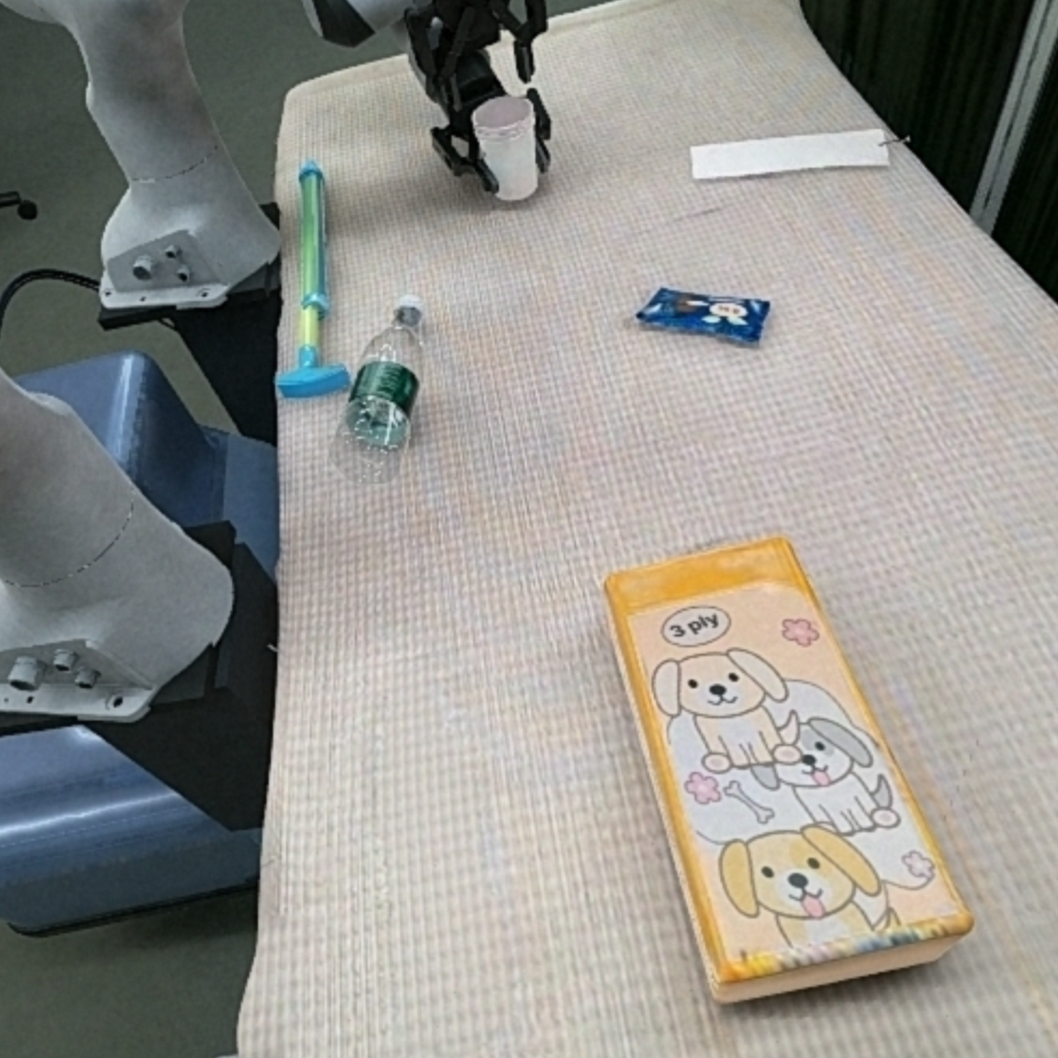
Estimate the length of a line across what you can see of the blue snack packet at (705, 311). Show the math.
True span ≈ 11.0 cm
Edge pixels: (650, 301), (763, 322)
Span in pixels = √((763 - 650)² + (322 - 301)²) = 115 px
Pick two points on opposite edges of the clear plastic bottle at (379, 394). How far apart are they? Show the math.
True span ≈ 5.9 cm
Edge pixels: (353, 385), (414, 406)
Span in pixels = √((414 - 353)² + (406 - 385)²) = 65 px
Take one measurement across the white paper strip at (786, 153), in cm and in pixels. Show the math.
True span ≈ 20.5 cm
Edge pixels: (692, 161), (885, 146)
Span in pixels = √((885 - 692)² + (161 - 146)²) = 194 px
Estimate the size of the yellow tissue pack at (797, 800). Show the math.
True span ≈ 25.2 cm
Edge pixels: (723, 541), (849, 978)
Span in pixels = √((849 - 723)² + (978 - 541)²) = 455 px
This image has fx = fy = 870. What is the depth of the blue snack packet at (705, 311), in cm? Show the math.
Depth = focal length · true span / span in pixels = 870 · 11.0 / 115 = 83.2 cm
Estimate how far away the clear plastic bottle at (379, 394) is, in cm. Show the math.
Depth = focal length · true span / span in pixels = 870 · 5.9 / 65 = 79.0 cm
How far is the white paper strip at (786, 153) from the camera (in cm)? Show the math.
Depth = focal length · true span / span in pixels = 870 · 20.5 / 194 = 91.9 cm
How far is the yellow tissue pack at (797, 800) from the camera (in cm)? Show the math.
Depth = focal length · true span / span in pixels = 870 · 25.2 / 455 = 48.2 cm
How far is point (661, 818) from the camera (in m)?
0.567
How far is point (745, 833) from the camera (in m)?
0.467
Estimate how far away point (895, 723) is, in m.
0.576
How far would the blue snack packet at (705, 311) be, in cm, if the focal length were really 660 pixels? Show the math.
Depth = focal length · true span / span in pixels = 660 · 11.0 / 115 = 63.1 cm
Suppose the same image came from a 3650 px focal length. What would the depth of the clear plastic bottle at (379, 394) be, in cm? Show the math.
Depth = focal length · true span / span in pixels = 3650 · 5.9 / 65 = 331.3 cm
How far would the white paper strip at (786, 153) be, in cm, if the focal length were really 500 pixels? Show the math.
Depth = focal length · true span / span in pixels = 500 · 20.5 / 194 = 52.8 cm
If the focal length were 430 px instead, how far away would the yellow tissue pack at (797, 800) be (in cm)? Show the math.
Depth = focal length · true span / span in pixels = 430 · 25.2 / 455 = 23.8 cm
